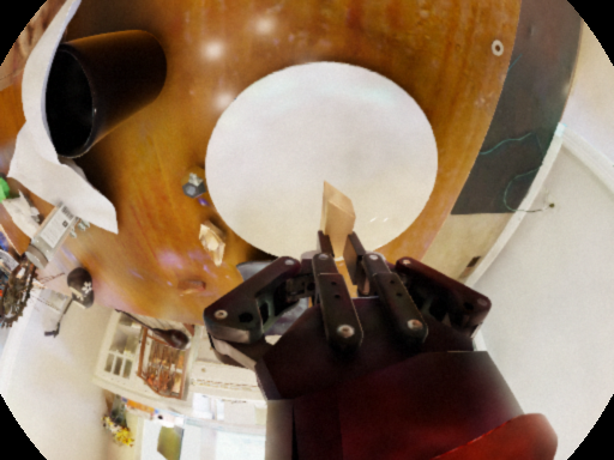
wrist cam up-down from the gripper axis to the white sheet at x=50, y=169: 0.081 m up
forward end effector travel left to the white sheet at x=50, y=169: 0.071 m
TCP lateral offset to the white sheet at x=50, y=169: 0.385 m to the left
